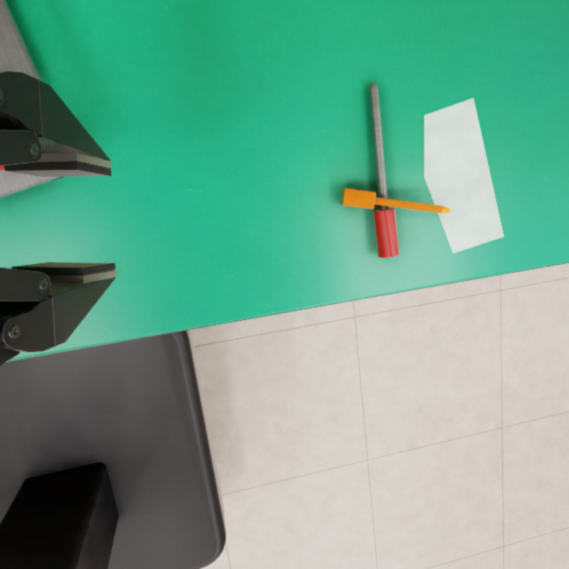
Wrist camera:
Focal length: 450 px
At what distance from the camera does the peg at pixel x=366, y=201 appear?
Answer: 311 millimeters or so.
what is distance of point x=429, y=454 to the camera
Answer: About 1388 millimeters.
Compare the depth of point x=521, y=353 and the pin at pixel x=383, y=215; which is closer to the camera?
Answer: Looks like the pin at pixel x=383, y=215.
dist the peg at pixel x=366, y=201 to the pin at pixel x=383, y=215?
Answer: Looks like 17 millimeters.
